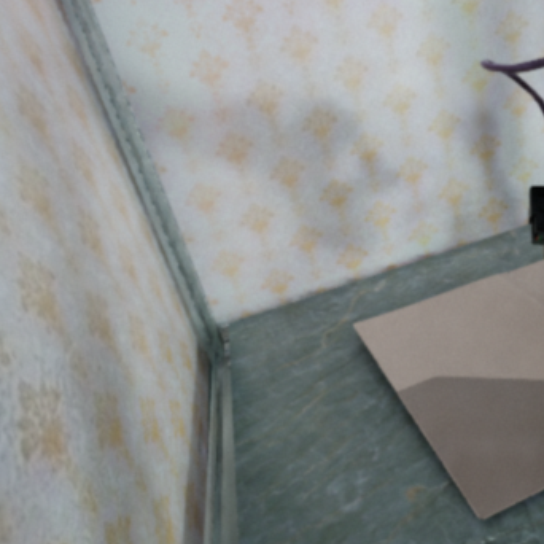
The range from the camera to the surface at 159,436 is 50.5cm.
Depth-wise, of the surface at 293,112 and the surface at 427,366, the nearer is the surface at 427,366.
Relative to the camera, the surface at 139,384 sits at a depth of 49.2cm.
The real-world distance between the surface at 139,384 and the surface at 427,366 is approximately 32.2cm.
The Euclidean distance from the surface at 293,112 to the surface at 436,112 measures 24.8cm.
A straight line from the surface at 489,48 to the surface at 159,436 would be 75.4cm long.
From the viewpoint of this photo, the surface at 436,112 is 74.3cm away.
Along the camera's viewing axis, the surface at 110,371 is 43.3cm out.
